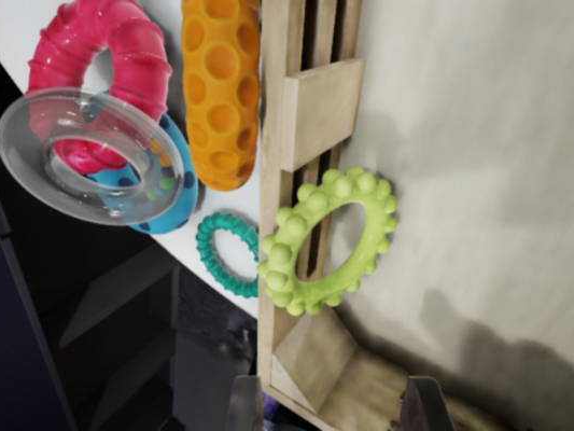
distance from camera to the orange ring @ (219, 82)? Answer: approx. 101mm
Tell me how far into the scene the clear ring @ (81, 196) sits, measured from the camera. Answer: approx. 196mm
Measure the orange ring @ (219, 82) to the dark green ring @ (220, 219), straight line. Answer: approx. 133mm
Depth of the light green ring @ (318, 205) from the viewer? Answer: approx. 125mm
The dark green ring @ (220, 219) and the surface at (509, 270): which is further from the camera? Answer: the dark green ring @ (220, 219)
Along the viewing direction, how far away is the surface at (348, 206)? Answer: approx. 177mm
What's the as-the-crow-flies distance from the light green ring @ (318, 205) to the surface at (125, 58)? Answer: approx. 120mm
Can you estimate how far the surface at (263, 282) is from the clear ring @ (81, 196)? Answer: approx. 114mm
